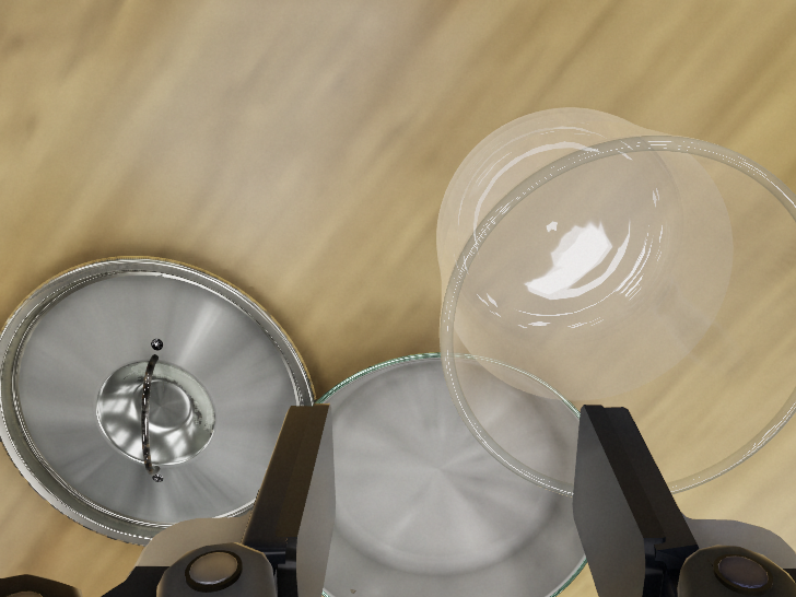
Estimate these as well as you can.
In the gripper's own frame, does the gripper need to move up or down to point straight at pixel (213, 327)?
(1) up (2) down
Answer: (2)
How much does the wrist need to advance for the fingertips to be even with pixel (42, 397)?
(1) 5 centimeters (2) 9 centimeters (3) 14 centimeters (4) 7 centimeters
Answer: (3)
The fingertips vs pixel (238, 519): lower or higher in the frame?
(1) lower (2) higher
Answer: (2)
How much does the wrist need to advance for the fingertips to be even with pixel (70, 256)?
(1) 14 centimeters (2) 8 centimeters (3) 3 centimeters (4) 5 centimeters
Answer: (1)
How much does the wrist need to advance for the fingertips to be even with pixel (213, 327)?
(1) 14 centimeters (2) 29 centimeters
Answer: (1)
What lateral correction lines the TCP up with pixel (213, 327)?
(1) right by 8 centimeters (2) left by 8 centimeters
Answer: (2)
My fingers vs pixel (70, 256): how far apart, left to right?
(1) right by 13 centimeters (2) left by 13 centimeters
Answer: (2)
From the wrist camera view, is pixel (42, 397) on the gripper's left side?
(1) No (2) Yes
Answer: (2)
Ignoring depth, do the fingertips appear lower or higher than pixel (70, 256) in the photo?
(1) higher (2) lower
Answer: (2)
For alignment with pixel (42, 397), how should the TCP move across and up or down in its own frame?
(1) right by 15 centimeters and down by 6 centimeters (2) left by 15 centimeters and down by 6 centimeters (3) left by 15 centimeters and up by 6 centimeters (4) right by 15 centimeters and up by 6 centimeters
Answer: (2)
